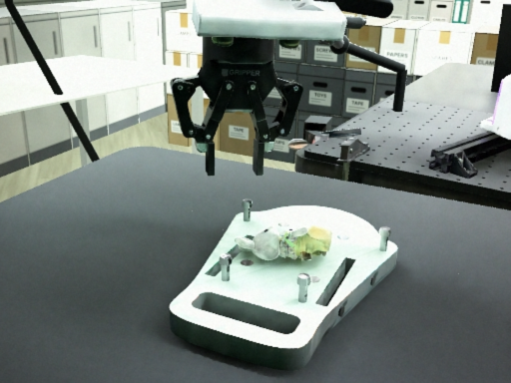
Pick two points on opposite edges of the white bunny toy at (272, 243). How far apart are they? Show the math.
Actual size ≈ 9.1 cm
Edge pixels: (237, 245), (331, 242)
Size in pixels = sqrt((331 - 237)^2 + (245 - 242)^2) = 94 px
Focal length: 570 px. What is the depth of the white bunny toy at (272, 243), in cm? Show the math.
Distance from the camera = focal length * actual size / size in pixels = 570 * 9.1 / 94 = 55.2 cm
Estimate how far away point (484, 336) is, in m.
0.498
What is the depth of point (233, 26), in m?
0.477
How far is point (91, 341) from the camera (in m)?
0.479
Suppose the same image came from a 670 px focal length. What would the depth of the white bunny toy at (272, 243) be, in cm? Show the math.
Distance from the camera = focal length * actual size / size in pixels = 670 * 9.1 / 94 = 64.9 cm
